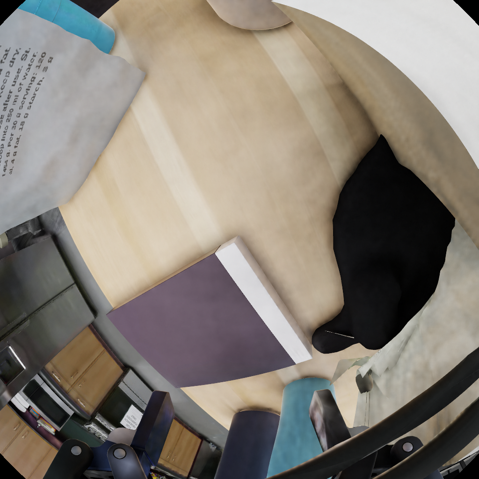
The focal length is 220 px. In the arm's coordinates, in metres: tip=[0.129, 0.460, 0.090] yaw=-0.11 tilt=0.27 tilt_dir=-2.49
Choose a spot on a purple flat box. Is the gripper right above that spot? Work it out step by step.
Purple flat box: pixel (251, 334)
Spot straight below the gripper: (261, 302)
Offset right in the picture ≈ -0.007 m
Offset up in the picture ≈ -0.039 m
Picture right, in the arm's axes = (cos(yaw), sin(yaw)) = (cos(-0.11), sin(-0.11)) = (0.994, -0.110)
Picture up, in the arm's axes = (-sin(yaw), cos(yaw)) = (0.110, 0.994)
Move = offset right × picture right + offset up × picture up = -0.007 × (0.994, -0.110) + (-0.039) × (0.110, 0.994) = (-0.011, -0.038) m
New position = tip + move = (0.129, 0.460) + (-0.011, -0.038) = (0.118, 0.422) m
Distance to move = √((-0.011)² + (-0.038)²) = 0.040 m
Lined up (within 0.02 m)? 0.040 ≥ 0.02, so no
